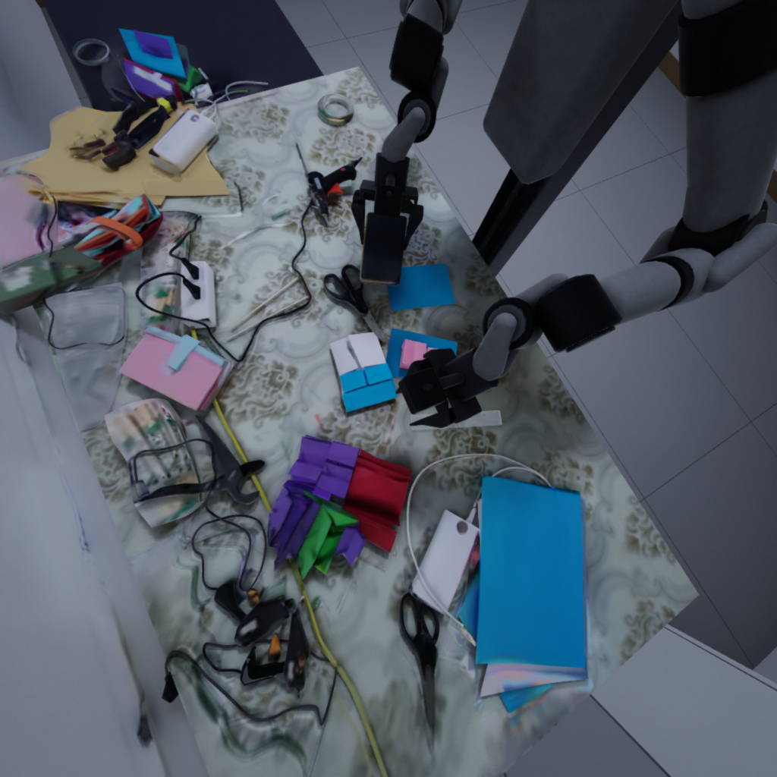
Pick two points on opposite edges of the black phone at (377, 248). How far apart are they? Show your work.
Physical size ~ 8.2 cm
Opposite edges: (362, 247), (403, 251)
Size in the image = sqrt((403 - 362)**2 + (251 - 247)**2) = 41 px
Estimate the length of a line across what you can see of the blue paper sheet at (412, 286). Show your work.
Physical size ~ 14.9 cm
Opposite edges: (387, 290), (450, 282)
Size in the image = sqrt((450 - 387)**2 + (290 - 282)**2) = 64 px
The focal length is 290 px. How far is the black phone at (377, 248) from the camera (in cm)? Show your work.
Depth = focal length * physical size / size in the image = 290 * 8.2 / 41 = 58.0 cm
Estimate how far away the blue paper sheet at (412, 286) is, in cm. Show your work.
Depth = focal length * physical size / size in the image = 290 * 14.9 / 64 = 67.5 cm
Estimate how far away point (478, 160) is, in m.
1.751
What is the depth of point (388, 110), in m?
1.768
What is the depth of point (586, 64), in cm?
38.9
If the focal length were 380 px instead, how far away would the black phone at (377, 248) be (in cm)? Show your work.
Depth = focal length * physical size / size in the image = 380 * 8.2 / 41 = 76.0 cm
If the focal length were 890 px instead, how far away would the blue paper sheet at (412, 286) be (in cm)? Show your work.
Depth = focal length * physical size / size in the image = 890 * 14.9 / 64 = 207.2 cm
